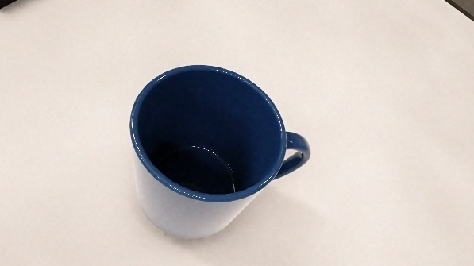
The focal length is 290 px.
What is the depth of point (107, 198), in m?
0.205
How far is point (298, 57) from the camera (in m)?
0.335
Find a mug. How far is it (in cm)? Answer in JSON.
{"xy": [213, 158], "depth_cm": 23.8}
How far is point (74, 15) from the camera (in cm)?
26.1
